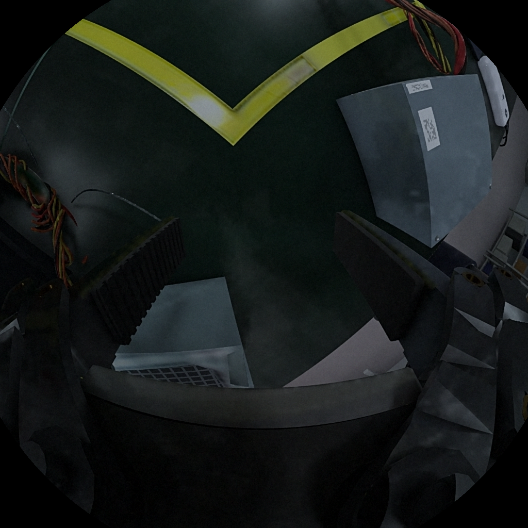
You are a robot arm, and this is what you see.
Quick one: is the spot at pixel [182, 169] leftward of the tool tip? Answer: Yes.
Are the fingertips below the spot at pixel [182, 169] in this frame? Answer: Yes.
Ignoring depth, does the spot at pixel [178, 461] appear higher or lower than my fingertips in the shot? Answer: Lower.
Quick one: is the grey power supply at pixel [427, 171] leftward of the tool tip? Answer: No.
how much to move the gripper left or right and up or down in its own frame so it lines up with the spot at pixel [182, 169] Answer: Left 6.6 cm; up 3.0 cm.
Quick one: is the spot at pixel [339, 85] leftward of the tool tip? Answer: No.
